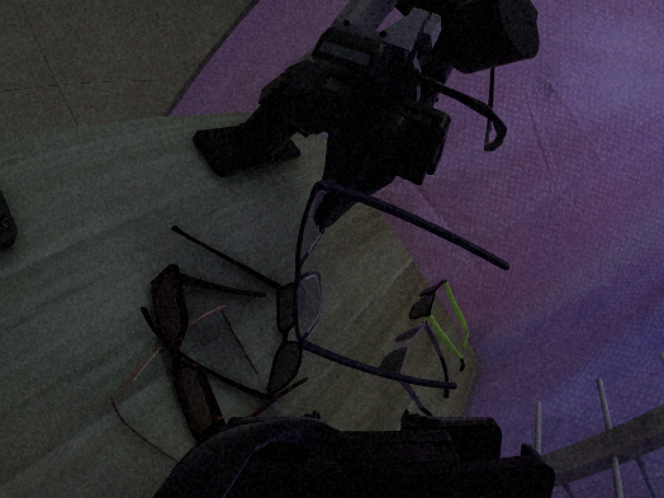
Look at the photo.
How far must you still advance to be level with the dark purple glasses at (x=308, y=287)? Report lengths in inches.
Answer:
Roughly 5 in.
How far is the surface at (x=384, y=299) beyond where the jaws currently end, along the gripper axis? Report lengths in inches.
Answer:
17 in in the pointing direction.
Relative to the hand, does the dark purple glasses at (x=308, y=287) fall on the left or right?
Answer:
Left, I think.
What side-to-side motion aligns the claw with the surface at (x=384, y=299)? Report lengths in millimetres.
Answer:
I'd say 35 mm right.
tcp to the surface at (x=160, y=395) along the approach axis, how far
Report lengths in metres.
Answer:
Around 0.10 m to go.
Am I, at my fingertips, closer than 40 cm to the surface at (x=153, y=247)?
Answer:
yes
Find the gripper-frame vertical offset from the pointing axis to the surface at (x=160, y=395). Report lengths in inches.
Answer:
Move 1 in down.
